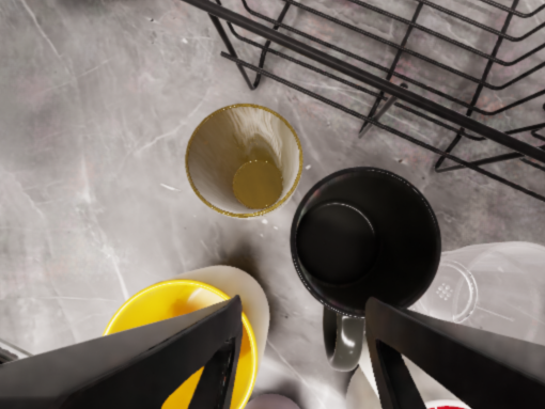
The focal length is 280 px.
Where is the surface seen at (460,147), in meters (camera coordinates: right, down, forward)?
(0.177, -0.053, 0.244)

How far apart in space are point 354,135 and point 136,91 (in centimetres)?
20.9

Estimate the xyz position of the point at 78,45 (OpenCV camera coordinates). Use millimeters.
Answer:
(-183, -152, 283)

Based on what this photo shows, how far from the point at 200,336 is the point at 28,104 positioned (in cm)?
32.9

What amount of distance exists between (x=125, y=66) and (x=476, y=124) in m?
0.295

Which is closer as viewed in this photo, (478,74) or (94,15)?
(478,74)

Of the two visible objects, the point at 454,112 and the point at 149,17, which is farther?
the point at 149,17

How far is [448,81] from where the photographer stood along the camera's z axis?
25.4 cm

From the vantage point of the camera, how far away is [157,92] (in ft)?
0.890

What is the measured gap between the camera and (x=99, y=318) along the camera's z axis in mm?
245

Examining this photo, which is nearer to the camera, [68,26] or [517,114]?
[517,114]

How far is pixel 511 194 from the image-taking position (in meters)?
0.235

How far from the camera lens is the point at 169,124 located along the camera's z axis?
0.266 m

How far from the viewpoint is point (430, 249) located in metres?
0.146

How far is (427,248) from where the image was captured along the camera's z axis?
14.8 centimetres

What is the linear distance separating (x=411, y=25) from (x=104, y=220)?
0.322 metres

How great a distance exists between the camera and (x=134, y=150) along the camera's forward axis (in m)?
0.265
